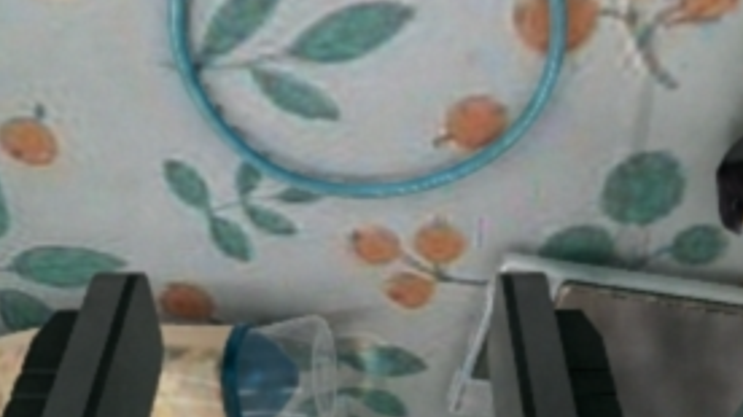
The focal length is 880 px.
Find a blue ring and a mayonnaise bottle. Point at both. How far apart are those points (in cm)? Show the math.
Blue ring: pixel (179, 47), depth ≈ 29.3 cm
Mayonnaise bottle: pixel (214, 404), depth ≈ 35.4 cm
Difference across the image ≈ 13.7 cm
Depth difference = 35.4 − 29.3 = 6.1 cm
Straight-line distance = √(difference across the image² + depth difference²) = √(13.7² + 6.1²) = 15.0 cm
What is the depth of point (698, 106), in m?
0.307
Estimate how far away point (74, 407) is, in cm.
10.9
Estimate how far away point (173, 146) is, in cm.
32.6
